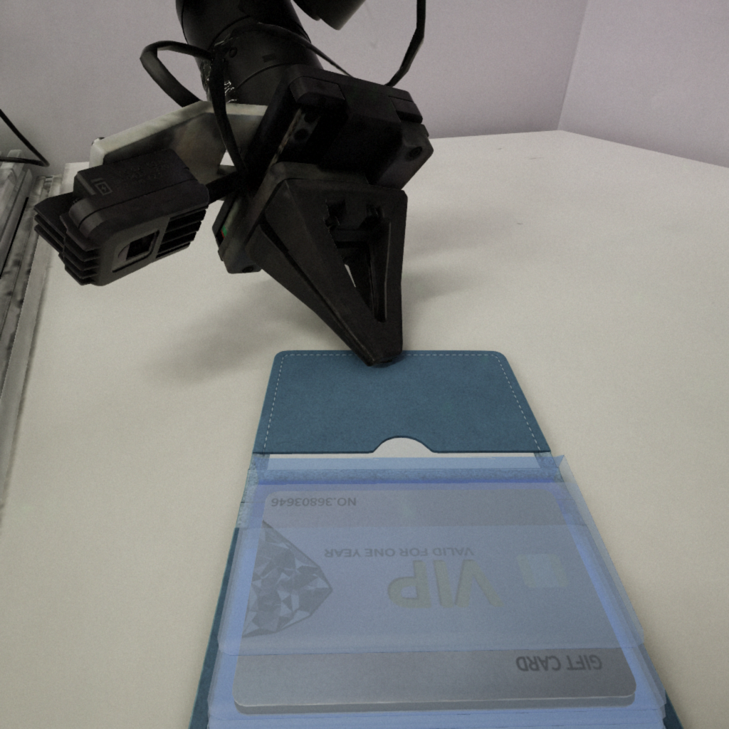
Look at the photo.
| point (332, 453) camera depth | 16.2 centimetres. |
| nearer of point (456, 154) and point (192, 711) | Point (192, 711). |
| distance point (411, 45) to point (132, 665) | 27.0 centimetres. |
| point (411, 45) depth value | 22.9 centimetres. |
